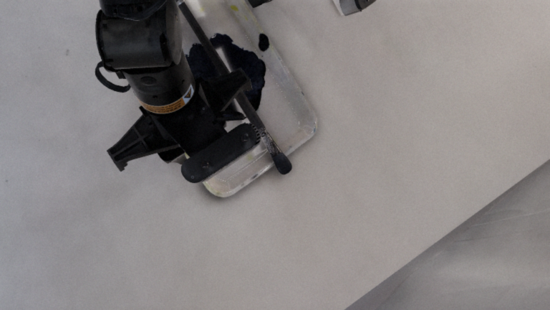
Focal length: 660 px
[request] Is distance camera to the dark paint brush located at <256, 120> smaller than 500 millimeters? Return a boolean.
[reply] false
[request] what depth is point <160, 126> at
I need it in millimeters.
[reply] 648 millimeters
[request] As seen in the photo, which lies farther from the camera: point <131, 258> or point <421, 120>?
[reply] point <421, 120>
[request] How far away does point <440, 185> sit from the point where this was shot? I need it in millimeters.
[reply] 989 millimeters
[request] Which is the more faraway one, point <66, 163> or point <326, 278>?
[reply] point <326, 278>
